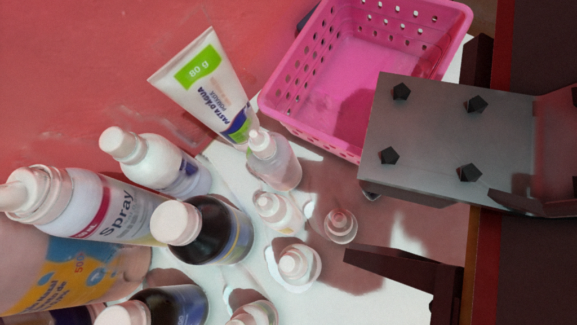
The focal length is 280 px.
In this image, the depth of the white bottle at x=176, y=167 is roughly 22.8 cm.
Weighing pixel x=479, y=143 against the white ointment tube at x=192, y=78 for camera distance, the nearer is pixel x=479, y=143.
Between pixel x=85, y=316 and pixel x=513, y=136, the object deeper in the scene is pixel x=85, y=316.
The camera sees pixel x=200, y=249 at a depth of 19.3 cm.
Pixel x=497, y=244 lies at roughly 6.2 cm from the camera.
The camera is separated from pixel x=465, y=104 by 6.4 cm.
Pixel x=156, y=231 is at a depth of 17.7 cm.
